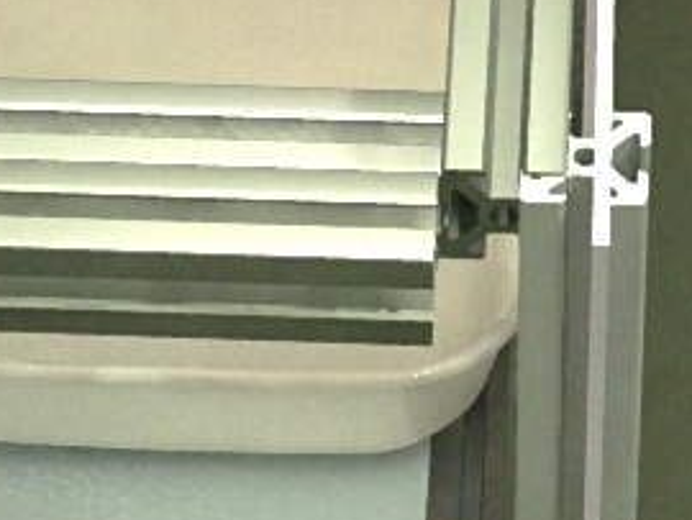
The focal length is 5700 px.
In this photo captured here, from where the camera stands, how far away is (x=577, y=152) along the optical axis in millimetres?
1340

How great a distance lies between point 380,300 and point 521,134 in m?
0.06

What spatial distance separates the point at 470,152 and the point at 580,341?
6.4cm

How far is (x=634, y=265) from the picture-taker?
52.78 inches

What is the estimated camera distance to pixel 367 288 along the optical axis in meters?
1.33

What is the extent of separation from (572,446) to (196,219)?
12.6 cm

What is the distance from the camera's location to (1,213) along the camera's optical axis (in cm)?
133.5

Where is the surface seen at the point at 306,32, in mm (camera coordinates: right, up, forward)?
(-19, 110, 2759)

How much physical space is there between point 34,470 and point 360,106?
124.5 cm

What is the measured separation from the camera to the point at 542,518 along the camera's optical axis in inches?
55.37

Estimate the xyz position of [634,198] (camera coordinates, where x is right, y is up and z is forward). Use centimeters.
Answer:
(6.7, 1.4, 132.8)

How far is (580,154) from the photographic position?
1.34m

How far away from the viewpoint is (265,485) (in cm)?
261.3

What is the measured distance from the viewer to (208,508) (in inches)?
102.48

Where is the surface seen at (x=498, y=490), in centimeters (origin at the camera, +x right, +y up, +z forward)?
(7.0, -10.6, 263.0)

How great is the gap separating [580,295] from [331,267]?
0.249ft

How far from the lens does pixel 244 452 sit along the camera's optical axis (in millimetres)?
2627

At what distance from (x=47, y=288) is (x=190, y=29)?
1433 mm
